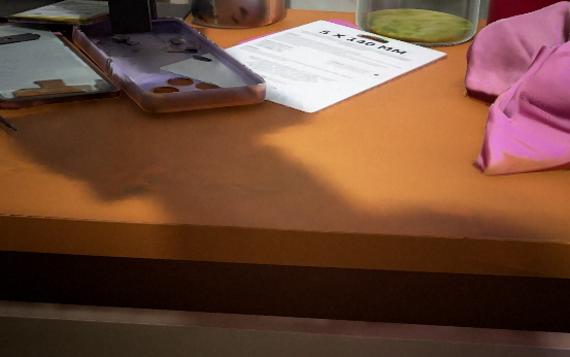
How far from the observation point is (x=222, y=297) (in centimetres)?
62.0

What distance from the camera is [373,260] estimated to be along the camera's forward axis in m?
0.588

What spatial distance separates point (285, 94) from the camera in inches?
30.36

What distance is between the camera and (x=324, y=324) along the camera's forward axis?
0.616m

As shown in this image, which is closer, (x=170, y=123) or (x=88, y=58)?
(x=170, y=123)

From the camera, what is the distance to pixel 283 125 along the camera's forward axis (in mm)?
723

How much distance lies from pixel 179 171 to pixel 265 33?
295 mm

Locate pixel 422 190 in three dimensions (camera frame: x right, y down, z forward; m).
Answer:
(0.076, 0.007, 0.637)

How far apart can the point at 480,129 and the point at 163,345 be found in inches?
9.97

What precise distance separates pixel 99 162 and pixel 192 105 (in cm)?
10.0

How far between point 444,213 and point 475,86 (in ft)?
0.632

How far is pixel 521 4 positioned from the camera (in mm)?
901

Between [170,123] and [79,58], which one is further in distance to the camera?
[79,58]

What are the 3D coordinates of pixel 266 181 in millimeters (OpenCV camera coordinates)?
(-10, 1, 639)

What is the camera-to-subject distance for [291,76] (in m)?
0.805

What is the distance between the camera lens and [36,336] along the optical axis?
2.013 ft

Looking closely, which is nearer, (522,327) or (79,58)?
(522,327)
